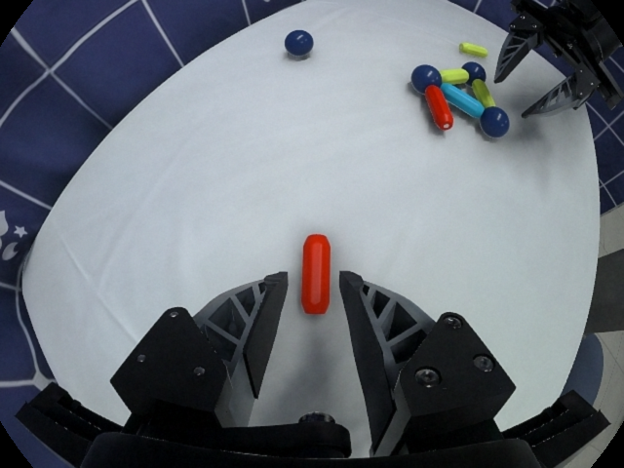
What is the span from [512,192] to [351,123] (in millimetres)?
174

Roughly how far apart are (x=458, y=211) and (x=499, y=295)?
0.08 metres

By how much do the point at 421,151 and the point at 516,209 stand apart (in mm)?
111

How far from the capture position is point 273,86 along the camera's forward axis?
0.769ft

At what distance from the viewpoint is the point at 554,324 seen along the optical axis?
0.484ft

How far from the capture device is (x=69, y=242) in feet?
0.61

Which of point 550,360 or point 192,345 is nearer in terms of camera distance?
point 192,345

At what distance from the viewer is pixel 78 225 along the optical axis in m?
0.19

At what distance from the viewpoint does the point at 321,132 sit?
0.21m

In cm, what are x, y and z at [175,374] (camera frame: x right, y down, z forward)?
(-2.7, 2.8, 3.9)

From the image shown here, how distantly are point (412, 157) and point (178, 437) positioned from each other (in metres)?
0.23

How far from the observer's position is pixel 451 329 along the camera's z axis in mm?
54

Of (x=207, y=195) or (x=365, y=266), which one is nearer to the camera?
(x=365, y=266)

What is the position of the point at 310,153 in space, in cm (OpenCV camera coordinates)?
(-0.1, -6.8, 20.4)

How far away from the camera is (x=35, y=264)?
0.18 m

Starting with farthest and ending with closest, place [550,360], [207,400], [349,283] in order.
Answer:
[550,360] > [349,283] > [207,400]

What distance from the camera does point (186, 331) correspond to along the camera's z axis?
0.05 metres
